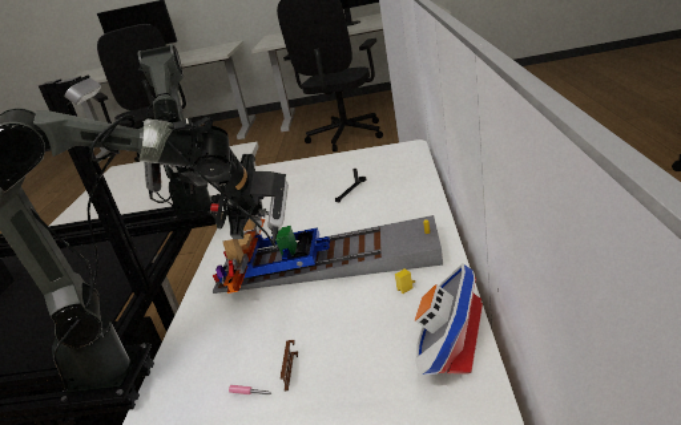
The green block seen at (x=287, y=241) is how far from the camera, in mm? Leave out the unit.
1065
Find out if the ladder seen at (x=287, y=373) is farther than 2000 millimetres from the camera
No
From this vantage point, how far off is the boat seen at (x=443, y=343), in mm? Leave out the unit.
730
Using depth, how far is the green block seen at (x=287, y=241) from the boat seen at (x=443, y=343), in mm? Leave out the unit.
441
Depth to the surface at (x=411, y=314), please. Report lengths in mm. Leave out the unit.
911
The surface at (x=331, y=380) or the grey slab seen at (x=389, y=251): which one is nearer the camera?
surface at (x=331, y=380)
distance camera the surface at (x=75, y=391)
Report lengths in mm. Leave out the unit.
821
Compare the depth of the surface at (x=245, y=303) and the surface at (x=587, y=187); which is closer to the camera?
surface at (x=587, y=187)
